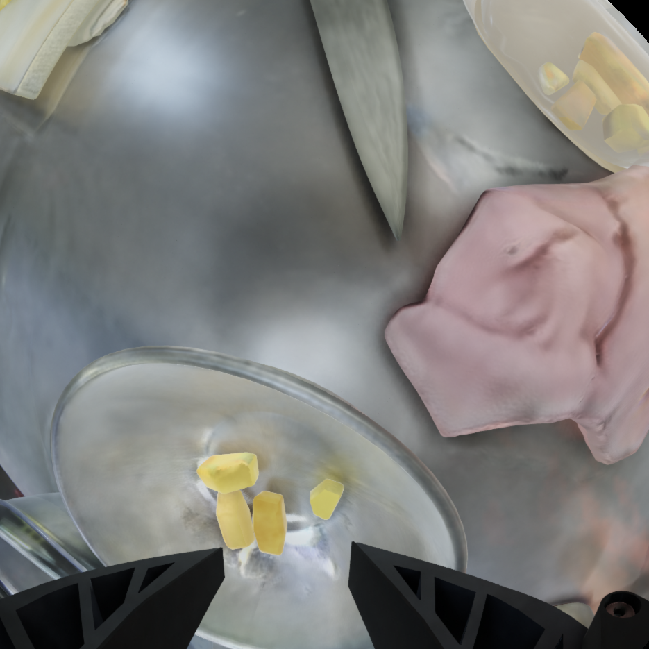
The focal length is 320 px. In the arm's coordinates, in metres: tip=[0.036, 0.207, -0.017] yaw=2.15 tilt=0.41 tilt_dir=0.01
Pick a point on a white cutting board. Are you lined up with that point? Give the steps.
White cutting board: at (37, 85)
Where the gripper would land: (326, 435)
Gap right in the image ≈ -0.185 m
Gap up in the image ≈ 0.216 m
Image right, in the arm's axes = (cos(yaw), sin(yaw)) = (cos(2.15), sin(2.15)) = (-0.547, 0.837)
Image up, in the arm's axes = (-sin(yaw), cos(yaw)) = (-0.837, -0.547)
Move = gap right * image right + gap up * image up = -0.185 * (-0.547, 0.837) + 0.216 * (-0.837, -0.547) = (-0.080, -0.273) m
Goal = tip + move = (0.036, 0.207) + (-0.080, -0.273) = (-0.044, -0.066) m
Distance to move = sqrt((-0.080)^2 + (-0.273)^2) = 0.284 m
Lined up (within 0.02 m)? 0.284 >= 0.02, so no
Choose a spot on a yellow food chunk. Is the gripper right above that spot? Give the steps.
Yellow food chunk: at (229, 522)
Where the gripper would land: (326, 435)
Gap right in the image ≈ -0.048 m
Gap up in the image ≈ -0.055 m
Image right, in the arm's axes = (cos(yaw), sin(yaw)) = (cos(2.15), sin(2.15)) = (-0.547, 0.837)
Image up, in the arm's axes = (-sin(yaw), cos(yaw)) = (-0.837, -0.547)
Move = gap right * image right + gap up * image up = -0.048 * (-0.547, 0.837) + (-0.055) * (-0.837, -0.547) = (0.072, -0.010) m
Goal = tip + move = (0.036, 0.207) + (0.072, -0.010) = (0.108, 0.197) m
Distance to move = sqrt(0.072^2 + (-0.010)^2) = 0.073 m
Lined up (within 0.02 m)? 0.073 >= 0.02, so no
